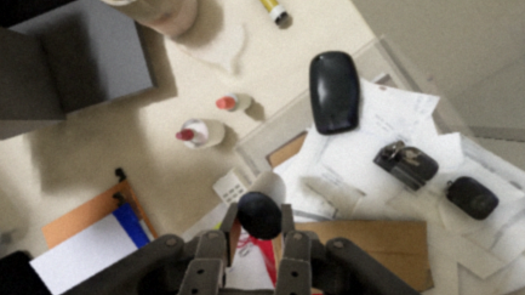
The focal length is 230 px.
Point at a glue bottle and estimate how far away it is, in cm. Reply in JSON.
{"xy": [215, 132], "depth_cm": 33.0}
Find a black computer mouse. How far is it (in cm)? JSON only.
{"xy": [336, 72], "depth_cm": 27.4}
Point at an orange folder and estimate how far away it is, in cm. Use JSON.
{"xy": [90, 213], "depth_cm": 41.6}
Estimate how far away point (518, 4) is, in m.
0.93
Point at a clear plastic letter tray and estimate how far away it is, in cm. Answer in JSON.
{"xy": [383, 58], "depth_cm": 29.8}
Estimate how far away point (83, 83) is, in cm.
34.9
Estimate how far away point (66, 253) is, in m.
0.41
